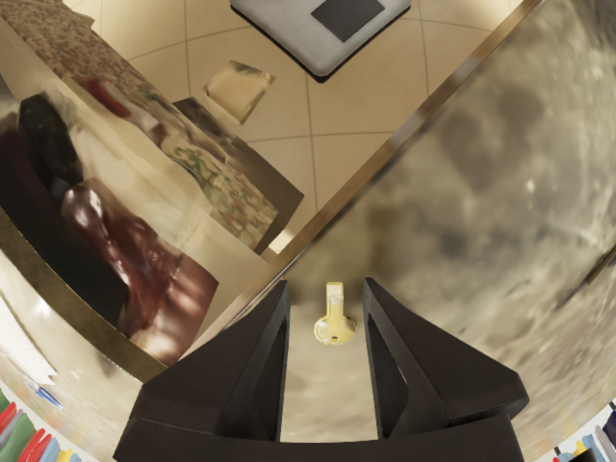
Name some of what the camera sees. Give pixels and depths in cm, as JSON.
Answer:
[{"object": "small brass key", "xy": [343, 326], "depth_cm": 12.0}]

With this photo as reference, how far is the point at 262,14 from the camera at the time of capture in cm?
73.4

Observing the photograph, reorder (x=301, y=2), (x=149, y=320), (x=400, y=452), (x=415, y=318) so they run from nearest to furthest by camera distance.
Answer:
(x=400, y=452) < (x=415, y=318) < (x=149, y=320) < (x=301, y=2)

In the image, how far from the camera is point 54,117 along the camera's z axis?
346 millimetres

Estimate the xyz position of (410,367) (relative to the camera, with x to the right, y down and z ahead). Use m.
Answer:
(0.023, 0.030, 0.056)

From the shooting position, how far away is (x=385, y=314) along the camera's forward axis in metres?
0.077

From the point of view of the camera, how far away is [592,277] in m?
0.108

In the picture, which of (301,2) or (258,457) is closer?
(258,457)

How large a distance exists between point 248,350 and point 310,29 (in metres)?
0.964

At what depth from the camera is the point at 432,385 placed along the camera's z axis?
0.043 metres

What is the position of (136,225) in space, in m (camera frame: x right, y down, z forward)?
(-0.262, -0.008, 0.380)

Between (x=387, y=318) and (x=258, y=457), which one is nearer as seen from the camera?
(x=258, y=457)

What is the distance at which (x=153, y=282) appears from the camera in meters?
0.364

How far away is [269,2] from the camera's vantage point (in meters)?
0.715

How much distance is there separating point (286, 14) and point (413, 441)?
3.330ft

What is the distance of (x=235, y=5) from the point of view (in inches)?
28.95

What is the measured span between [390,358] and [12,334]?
0.332 m

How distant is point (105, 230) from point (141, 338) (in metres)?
0.161
